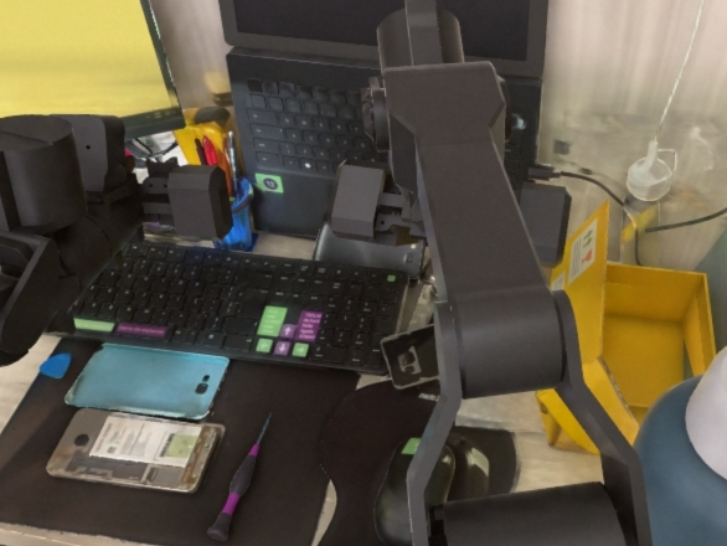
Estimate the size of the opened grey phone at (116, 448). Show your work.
Physical size ≈ 14.5 cm
Edge pixels: (60, 440), (208, 461)
Apparent size = √((208 − 60)² + (461 − 440)²) = 149 px
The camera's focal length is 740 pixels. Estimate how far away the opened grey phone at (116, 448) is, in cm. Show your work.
Depth = focal length × physical size / apparent size = 740 × 14.5 / 149 = 72.0 cm
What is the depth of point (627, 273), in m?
0.76
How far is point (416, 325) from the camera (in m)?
0.80
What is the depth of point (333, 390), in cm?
75.1
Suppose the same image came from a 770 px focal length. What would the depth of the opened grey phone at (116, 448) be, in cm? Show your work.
Depth = focal length × physical size / apparent size = 770 × 14.5 / 149 = 74.9 cm
